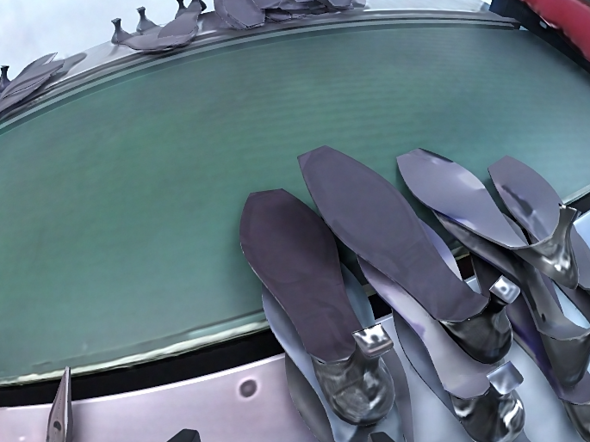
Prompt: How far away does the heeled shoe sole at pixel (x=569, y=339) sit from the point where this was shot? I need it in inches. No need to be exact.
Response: 7

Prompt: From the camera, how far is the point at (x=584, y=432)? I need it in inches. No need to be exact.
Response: 6

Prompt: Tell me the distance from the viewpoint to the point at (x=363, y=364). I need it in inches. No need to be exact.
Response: 6

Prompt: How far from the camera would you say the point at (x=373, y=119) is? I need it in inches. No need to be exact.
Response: 16

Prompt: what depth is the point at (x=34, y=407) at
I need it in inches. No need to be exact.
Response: 7

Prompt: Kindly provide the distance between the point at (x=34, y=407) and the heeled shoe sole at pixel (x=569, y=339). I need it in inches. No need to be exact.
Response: 17

